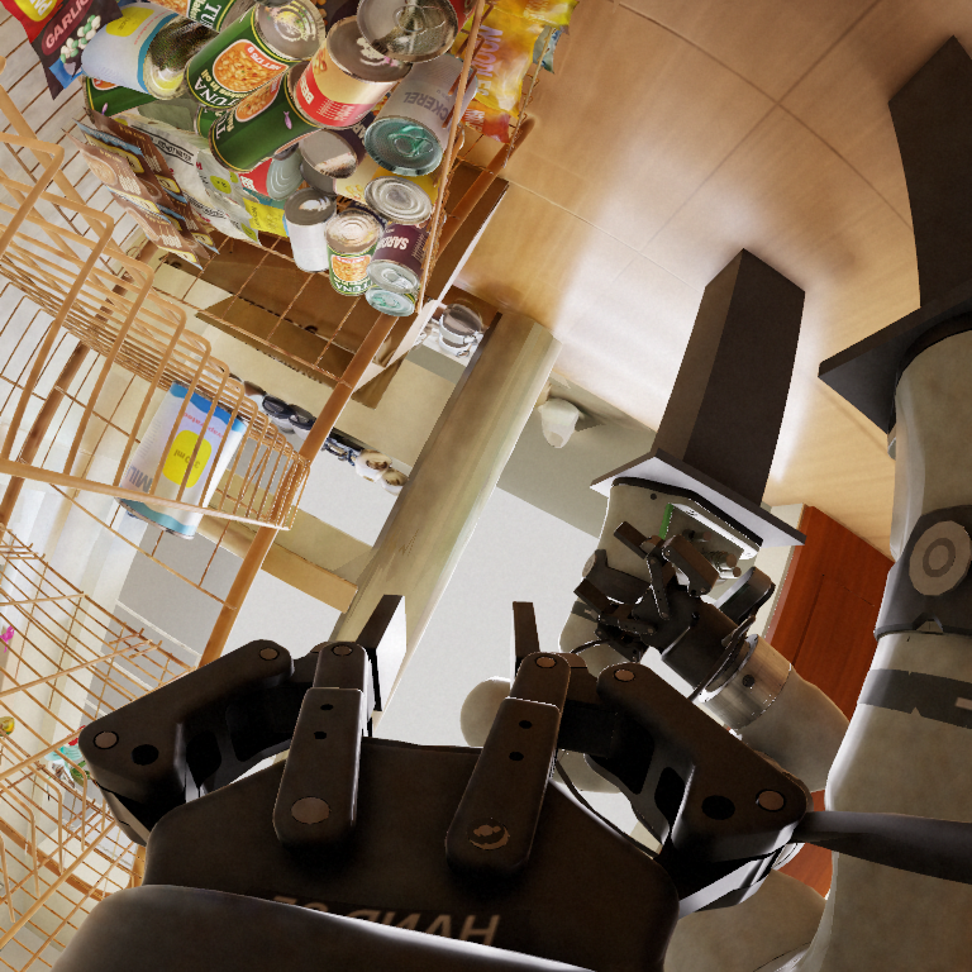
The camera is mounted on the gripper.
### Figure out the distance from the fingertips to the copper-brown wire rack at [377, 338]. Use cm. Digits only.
41

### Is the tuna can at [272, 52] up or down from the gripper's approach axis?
up

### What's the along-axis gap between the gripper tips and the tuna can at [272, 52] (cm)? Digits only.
7

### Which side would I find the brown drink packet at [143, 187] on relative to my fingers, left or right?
left

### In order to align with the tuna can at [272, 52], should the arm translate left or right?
left

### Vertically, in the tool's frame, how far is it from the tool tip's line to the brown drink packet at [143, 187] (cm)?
up by 27

